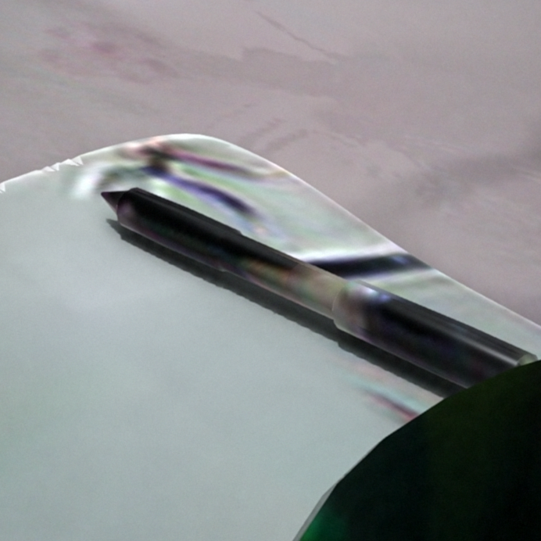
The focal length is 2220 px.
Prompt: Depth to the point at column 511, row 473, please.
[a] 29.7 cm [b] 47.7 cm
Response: [a]

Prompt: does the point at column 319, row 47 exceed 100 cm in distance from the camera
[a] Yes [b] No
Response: [b]

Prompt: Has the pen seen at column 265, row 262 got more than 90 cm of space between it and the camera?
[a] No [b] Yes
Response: [a]

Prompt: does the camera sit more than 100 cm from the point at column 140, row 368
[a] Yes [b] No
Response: [b]

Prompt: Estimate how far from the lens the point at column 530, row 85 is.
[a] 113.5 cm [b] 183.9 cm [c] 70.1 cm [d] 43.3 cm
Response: [c]

